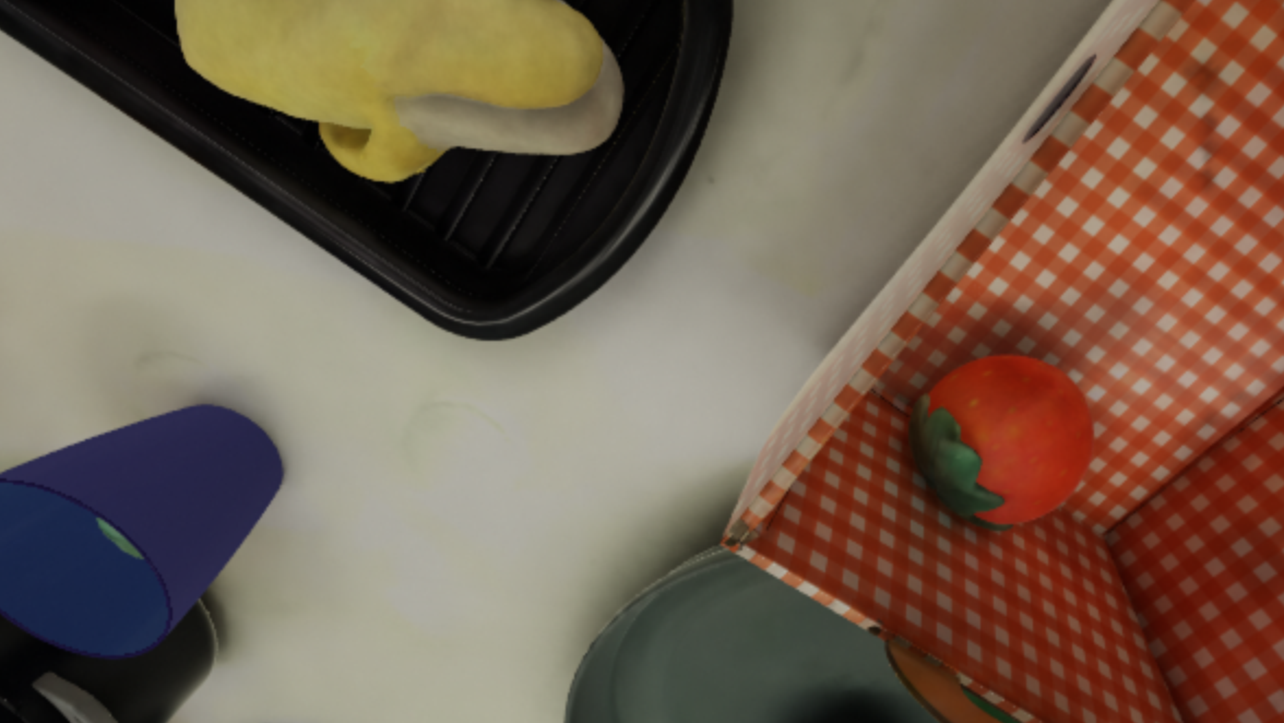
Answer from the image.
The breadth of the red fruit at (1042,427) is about 5.4cm.
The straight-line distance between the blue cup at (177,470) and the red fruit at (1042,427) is 29.7cm.
